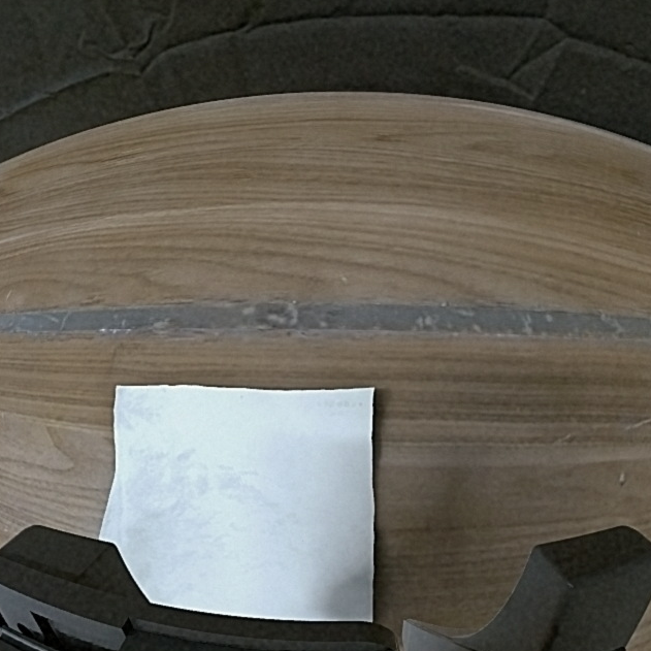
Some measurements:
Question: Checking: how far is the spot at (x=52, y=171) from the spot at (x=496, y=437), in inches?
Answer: approx 20 in

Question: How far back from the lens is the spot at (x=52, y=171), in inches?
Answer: Around 14 in.

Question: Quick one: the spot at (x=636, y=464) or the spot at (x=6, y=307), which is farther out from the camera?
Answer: The more distant is the spot at (x=6, y=307).

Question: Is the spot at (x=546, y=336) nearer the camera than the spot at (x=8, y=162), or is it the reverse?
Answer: The spot at (x=546, y=336).

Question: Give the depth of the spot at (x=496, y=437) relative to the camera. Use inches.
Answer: That's 7 in.

